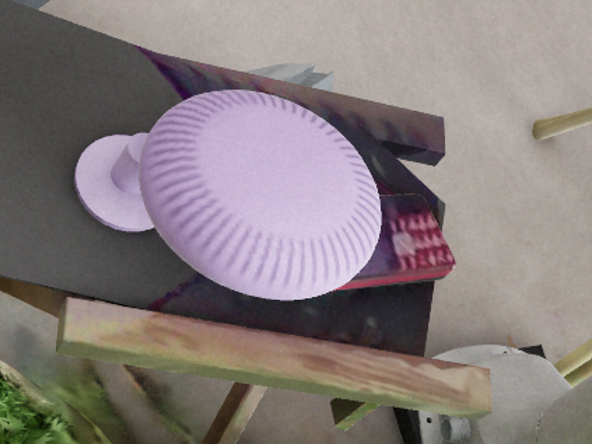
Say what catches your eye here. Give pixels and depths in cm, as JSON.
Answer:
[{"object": "small lilac fan", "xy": [301, 193], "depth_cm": 86.5}, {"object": "brown wooden folding stand", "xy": [438, 392], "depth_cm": 95.9}]

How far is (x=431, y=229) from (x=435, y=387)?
117 mm

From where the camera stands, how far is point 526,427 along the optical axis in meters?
1.204

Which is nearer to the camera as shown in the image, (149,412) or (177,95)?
(177,95)

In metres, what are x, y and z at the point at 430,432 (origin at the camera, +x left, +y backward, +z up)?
(-0.125, -1.303, -0.195)

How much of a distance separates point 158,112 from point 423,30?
0.636m

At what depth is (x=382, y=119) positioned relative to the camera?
1067mm

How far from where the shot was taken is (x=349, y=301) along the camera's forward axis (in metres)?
0.980

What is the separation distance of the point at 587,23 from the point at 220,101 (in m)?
0.874

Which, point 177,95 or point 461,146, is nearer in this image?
point 177,95

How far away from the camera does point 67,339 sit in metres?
0.885

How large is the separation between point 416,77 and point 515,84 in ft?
0.413

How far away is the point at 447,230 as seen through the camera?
4.769ft

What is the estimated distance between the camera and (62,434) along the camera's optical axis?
3.727 ft

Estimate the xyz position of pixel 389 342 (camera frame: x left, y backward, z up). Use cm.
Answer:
(-6.5, -97.7, -8.4)

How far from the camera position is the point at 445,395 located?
959 mm

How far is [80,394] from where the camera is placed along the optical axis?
48.39 inches

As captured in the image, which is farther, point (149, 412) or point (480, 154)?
point (480, 154)
